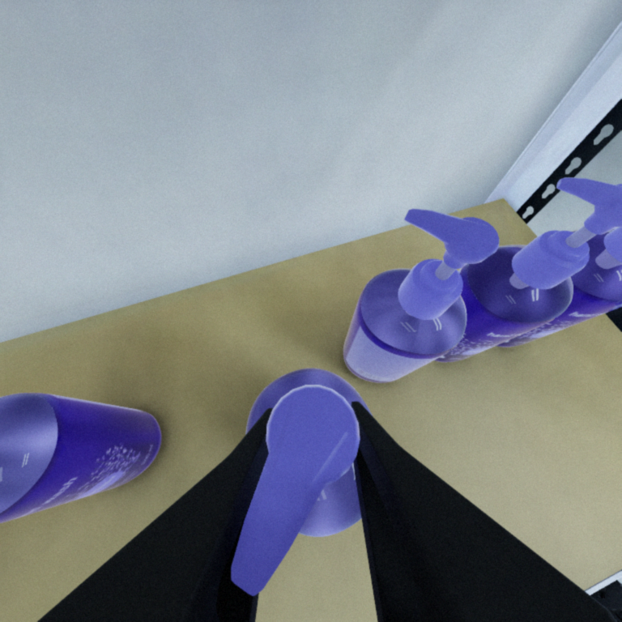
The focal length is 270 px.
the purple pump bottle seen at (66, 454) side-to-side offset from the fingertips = 14.2cm left
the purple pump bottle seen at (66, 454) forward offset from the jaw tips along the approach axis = 2.7cm
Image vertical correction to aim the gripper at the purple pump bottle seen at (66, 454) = down
